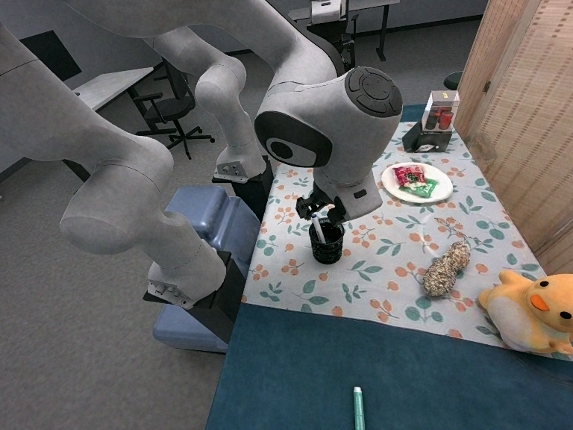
The width of the clear plastic box at (441, 114) is 4.2 inches.
The actual distance between the black box at (416, 134) and the green snack packet at (427, 192) is close to 10.4 inches.
The red snack packet at (410, 177) sits 31.3 inches from the camera.
For the yellow plush toy versus the clear plastic box at (441, 114), the deeper object is the clear plastic box.
Between the black box at (416, 134) and the green snack packet at (427, 192), the object deeper in the scene is the black box.
